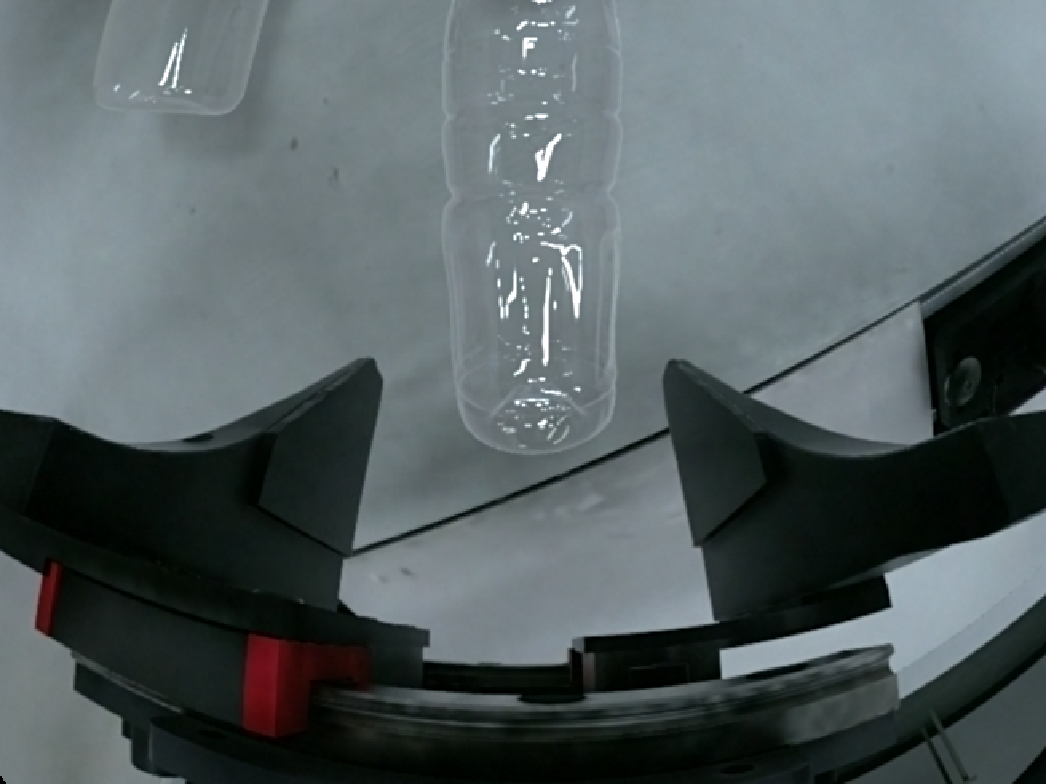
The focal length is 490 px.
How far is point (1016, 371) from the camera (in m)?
0.209
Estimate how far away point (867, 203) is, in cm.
20.0
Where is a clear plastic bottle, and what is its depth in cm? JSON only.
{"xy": [540, 50], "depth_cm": 12.3}
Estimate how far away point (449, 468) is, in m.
0.247
